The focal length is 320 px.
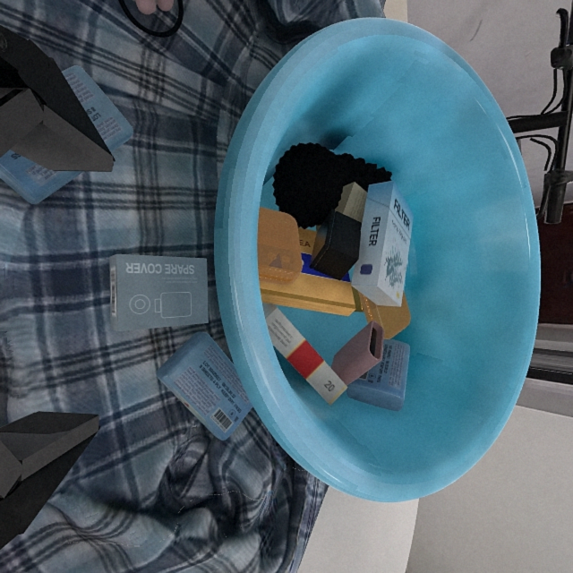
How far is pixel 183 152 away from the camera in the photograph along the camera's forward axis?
24.4cm

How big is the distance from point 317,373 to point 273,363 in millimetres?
99

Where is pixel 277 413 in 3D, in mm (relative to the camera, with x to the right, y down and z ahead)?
(-4, 59, 151)

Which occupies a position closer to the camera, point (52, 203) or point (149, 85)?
point (52, 203)

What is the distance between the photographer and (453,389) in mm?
288

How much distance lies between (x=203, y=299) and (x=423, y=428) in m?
0.199

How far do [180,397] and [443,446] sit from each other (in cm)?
19.6

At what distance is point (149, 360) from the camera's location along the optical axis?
22.5 cm

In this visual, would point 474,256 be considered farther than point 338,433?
Yes

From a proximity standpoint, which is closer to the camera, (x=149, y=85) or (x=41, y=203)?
(x=41, y=203)

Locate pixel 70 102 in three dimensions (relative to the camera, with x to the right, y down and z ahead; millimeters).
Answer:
(-73, -62, 109)

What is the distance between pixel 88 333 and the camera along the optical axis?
0.202m

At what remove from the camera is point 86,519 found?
0.183 metres

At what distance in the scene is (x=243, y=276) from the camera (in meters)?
0.143

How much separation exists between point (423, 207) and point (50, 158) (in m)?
0.327

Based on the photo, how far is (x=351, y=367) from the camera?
0.860 feet

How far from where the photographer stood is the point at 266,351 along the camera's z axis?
0.149 meters

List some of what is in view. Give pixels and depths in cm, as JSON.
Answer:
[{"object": "folding bicycle", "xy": [551, 190], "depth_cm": 82.0}, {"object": "blue tissue pack", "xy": [216, 408], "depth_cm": 23.8}, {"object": "grey box", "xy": [145, 285], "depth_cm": 20.7}, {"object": "black small box", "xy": [343, 249], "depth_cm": 23.6}]
